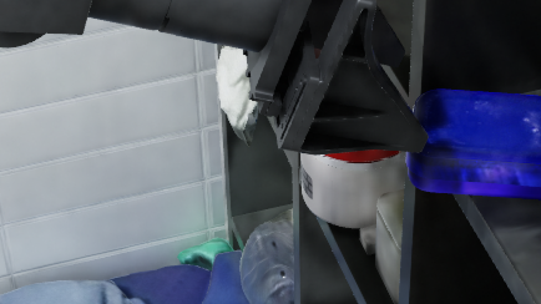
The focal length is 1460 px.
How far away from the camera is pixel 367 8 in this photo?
713 millimetres

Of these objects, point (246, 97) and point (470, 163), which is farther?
point (246, 97)

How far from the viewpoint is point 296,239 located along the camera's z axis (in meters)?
1.331

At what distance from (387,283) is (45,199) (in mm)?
541

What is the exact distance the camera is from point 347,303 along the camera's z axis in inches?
54.71

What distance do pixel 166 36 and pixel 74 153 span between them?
0.545 ft

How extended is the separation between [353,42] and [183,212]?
0.907 meters

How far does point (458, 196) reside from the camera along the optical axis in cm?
87.3

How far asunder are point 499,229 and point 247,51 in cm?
17.5

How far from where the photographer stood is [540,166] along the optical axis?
2.721 ft

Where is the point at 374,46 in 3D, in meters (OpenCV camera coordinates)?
(0.060, -0.061, 0.854)

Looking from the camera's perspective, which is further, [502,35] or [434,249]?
[434,249]

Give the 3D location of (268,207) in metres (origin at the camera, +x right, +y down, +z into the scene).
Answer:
(-0.002, 0.062, 1.638)

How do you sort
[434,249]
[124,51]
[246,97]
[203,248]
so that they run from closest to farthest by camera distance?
[434,249]
[246,97]
[124,51]
[203,248]

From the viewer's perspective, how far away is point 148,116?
1.534 m

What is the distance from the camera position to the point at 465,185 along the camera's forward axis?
846 mm

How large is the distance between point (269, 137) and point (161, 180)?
0.422 ft

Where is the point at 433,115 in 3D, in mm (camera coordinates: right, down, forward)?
(95, -21, 861)

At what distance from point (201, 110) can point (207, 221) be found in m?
0.160

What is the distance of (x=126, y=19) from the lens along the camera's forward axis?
74.9 centimetres

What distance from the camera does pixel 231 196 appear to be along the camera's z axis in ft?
5.283

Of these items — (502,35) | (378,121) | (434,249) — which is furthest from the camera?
(434,249)
